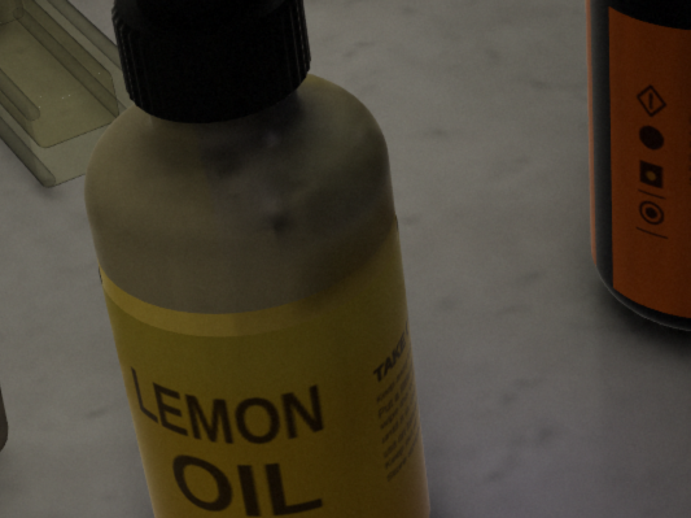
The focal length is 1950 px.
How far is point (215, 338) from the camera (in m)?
0.284
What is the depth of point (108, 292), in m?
0.297
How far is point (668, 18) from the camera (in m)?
0.324
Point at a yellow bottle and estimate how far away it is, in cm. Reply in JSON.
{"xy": [288, 495], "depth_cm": 30.1}
